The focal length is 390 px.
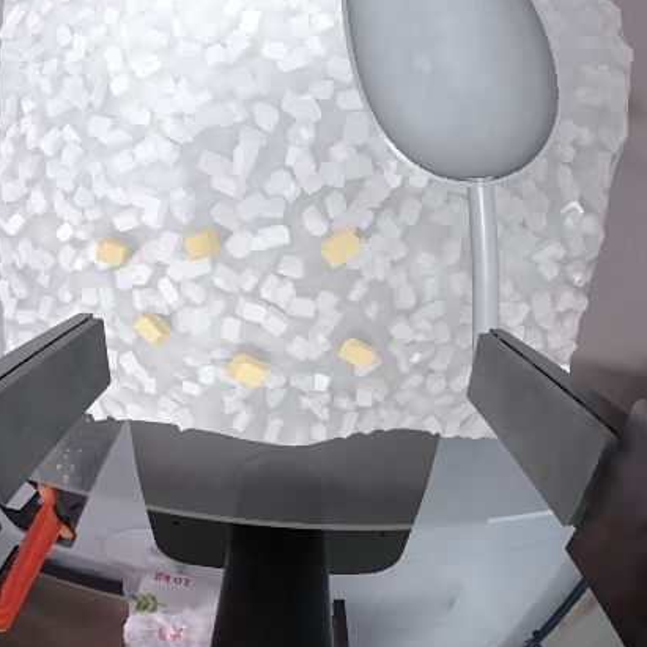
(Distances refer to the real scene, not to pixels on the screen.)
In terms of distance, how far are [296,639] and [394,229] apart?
44.1 cm

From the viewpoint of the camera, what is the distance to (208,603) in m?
1.11

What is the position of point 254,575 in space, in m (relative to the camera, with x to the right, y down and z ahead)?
(-0.084, 0.328, 0.435)

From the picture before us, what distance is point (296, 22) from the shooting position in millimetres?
141

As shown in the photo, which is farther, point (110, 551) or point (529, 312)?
point (110, 551)

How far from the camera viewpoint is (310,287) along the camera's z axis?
0.611 ft

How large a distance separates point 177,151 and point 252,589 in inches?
19.13

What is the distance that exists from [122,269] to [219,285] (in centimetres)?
5.0

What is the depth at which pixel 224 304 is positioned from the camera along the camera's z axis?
0.586 ft

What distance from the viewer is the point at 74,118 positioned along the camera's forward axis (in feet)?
0.47

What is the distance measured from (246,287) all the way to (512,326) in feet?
0.46

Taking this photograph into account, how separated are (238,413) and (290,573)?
0.38 metres

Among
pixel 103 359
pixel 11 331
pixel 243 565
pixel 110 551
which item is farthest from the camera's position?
pixel 110 551

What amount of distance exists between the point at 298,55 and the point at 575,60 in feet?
0.43

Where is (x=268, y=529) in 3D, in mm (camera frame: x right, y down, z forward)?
(-76, 299, 514)

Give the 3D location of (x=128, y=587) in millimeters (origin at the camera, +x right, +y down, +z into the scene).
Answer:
(-703, 995, 1108)

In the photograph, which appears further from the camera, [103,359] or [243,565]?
[243,565]

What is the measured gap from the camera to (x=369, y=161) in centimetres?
17.0

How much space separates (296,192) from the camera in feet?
0.56

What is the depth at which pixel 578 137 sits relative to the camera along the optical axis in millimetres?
151

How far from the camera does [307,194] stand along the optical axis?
0.18 meters

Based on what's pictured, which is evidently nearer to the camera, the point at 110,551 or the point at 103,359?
the point at 103,359

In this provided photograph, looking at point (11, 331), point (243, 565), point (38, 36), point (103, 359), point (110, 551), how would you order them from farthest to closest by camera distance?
point (110, 551) > point (243, 565) > point (11, 331) > point (38, 36) > point (103, 359)
